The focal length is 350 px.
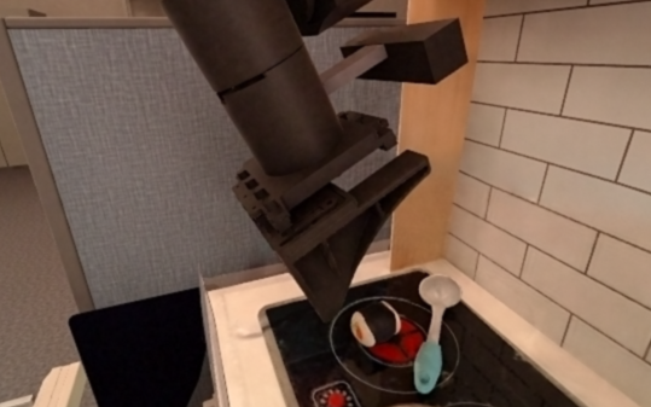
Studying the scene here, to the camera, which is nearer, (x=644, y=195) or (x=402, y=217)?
(x=644, y=195)

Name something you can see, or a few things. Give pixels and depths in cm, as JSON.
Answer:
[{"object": "sushi", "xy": [378, 327], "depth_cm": 29.0}, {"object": "grey ladle", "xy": [431, 291], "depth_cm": 36.4}]

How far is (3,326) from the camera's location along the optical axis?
1.20m

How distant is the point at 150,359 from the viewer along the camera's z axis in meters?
0.47

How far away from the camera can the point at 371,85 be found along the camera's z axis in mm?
448

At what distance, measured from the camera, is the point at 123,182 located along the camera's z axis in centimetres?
37.7

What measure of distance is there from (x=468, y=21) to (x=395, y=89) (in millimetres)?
146

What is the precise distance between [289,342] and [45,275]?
5.476 ft

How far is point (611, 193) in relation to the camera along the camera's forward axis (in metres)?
0.26

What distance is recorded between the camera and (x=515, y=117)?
0.32 metres

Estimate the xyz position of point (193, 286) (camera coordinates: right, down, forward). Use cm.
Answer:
(-17.2, 10.8, 45.7)

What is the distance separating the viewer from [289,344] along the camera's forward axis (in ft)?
1.00

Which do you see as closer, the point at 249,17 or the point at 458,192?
the point at 249,17

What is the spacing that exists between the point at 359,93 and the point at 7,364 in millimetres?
1351

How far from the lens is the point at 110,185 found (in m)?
0.37

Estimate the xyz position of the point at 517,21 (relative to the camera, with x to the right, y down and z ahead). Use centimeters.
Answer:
(15.8, -15.1, 29.8)

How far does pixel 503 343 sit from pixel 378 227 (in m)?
0.19

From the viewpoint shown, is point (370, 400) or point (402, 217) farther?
point (402, 217)
